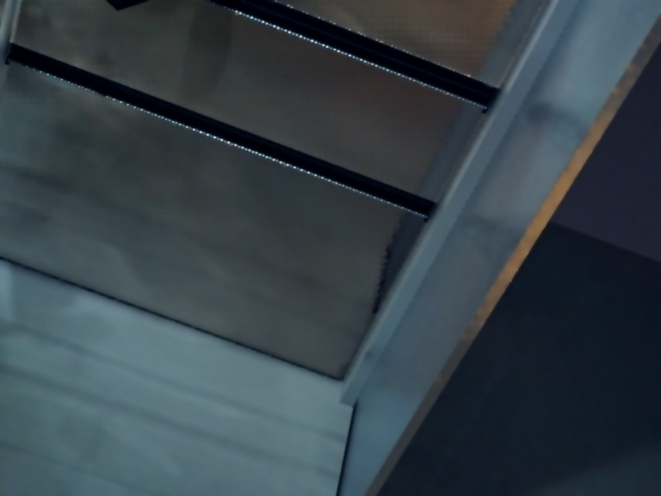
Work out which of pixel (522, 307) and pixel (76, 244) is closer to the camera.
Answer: pixel (76, 244)
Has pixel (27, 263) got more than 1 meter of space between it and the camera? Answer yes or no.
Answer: yes
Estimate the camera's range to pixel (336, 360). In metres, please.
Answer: approx. 2.80 meters
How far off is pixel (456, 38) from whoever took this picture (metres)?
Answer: approx. 2.23 meters
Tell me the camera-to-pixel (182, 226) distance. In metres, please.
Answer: approx. 2.62 meters
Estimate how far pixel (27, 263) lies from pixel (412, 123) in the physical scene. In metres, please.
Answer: approx. 0.89 meters
